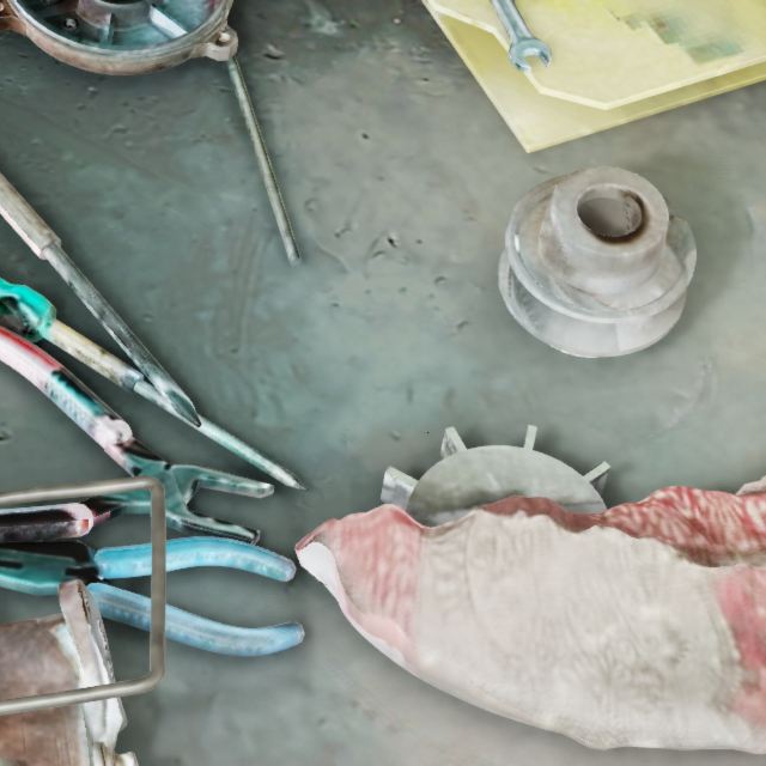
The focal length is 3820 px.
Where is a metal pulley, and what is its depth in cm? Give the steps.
Position in the image: (583, 262)
Edges: (577, 356), (617, 167)
Span in pixels = √((617 - 577)² + (356 - 167)²) = 193 px
Real span ≈ 8.7 cm
Distance = focal length × real span / span in pixels = 3820 × 8.7 / 193 = 172.2 cm
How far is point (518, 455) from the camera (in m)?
1.665
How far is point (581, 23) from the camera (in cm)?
180.3
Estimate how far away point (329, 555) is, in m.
1.613
